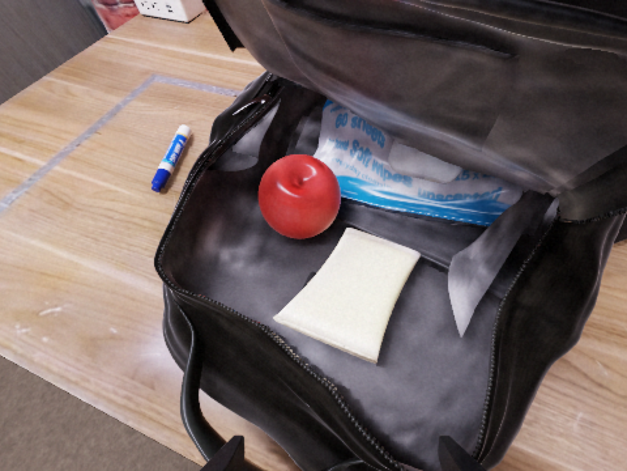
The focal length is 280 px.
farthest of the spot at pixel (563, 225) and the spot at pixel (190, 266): The spot at pixel (190, 266).
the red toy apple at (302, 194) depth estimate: 232 mm.
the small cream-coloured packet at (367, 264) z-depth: 230 mm.
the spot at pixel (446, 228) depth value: 265 mm.
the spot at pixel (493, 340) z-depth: 177 mm.
